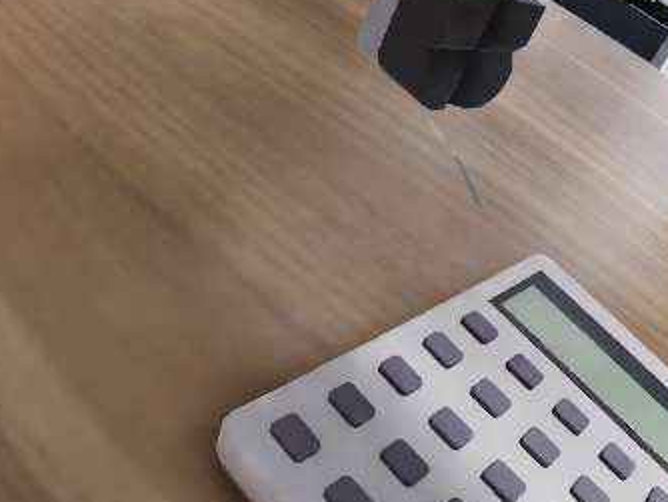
In this image, the depth of the light grey calculator at (x=461, y=433) is roughly 8.3 centimetres.
Measured in 3D, the distance from pixel (x=243, y=125) to the light grey calculator at (x=461, y=433) is 9.0 centimetres.
From the lens, pixel (x=255, y=141) is about 14.0 centimetres away.
